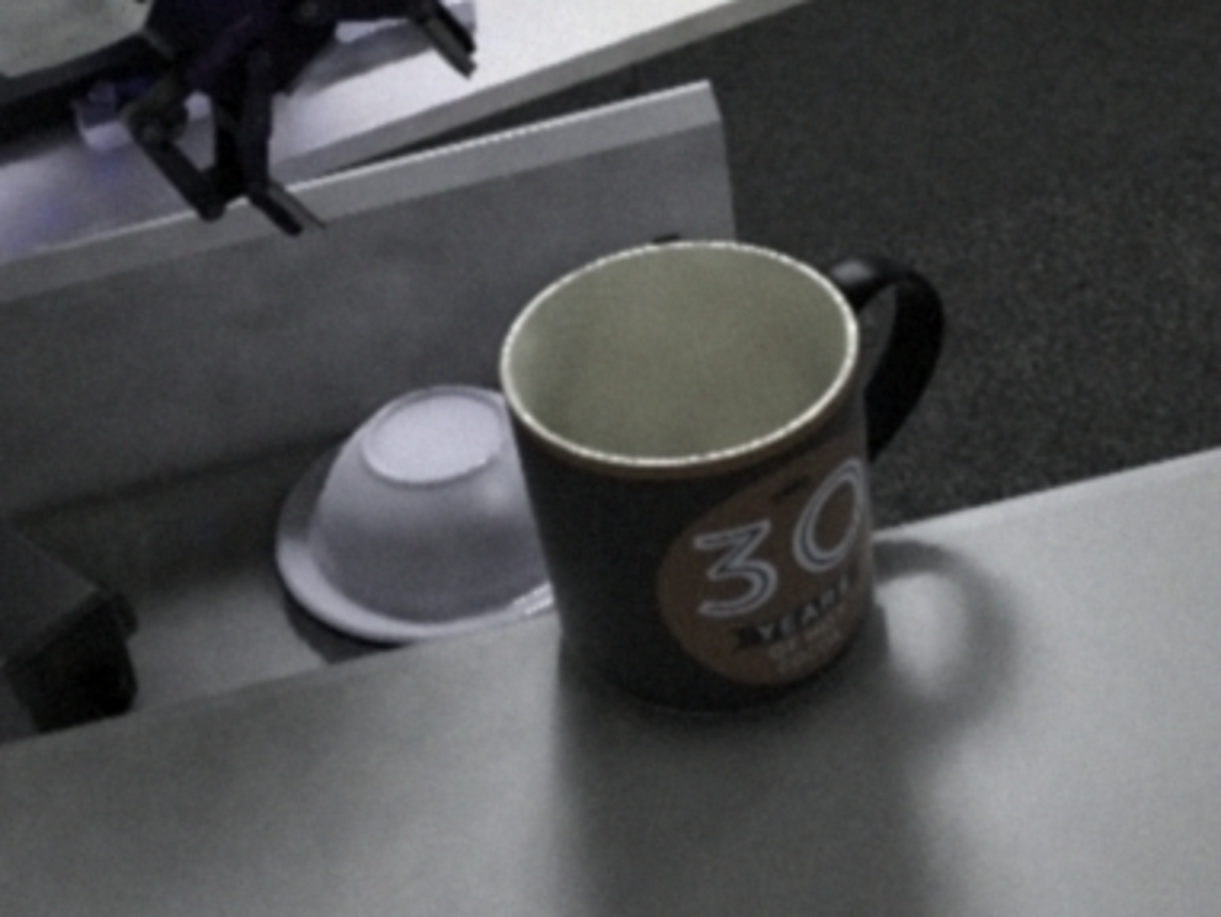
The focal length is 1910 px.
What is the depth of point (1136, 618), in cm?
49.7
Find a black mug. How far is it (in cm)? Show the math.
Location: (701, 567)
Endpoints: (705, 715), (727, 242)
Size in the image = sqrt((727 - 705)^2 + (715 - 242)^2) = 474 px
True size: about 12.4 cm
Depth = focal length * true size / size in the image = 1910 * 12.4 / 474 = 50.0 cm
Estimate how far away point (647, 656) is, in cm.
49.2
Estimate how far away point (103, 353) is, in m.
0.894
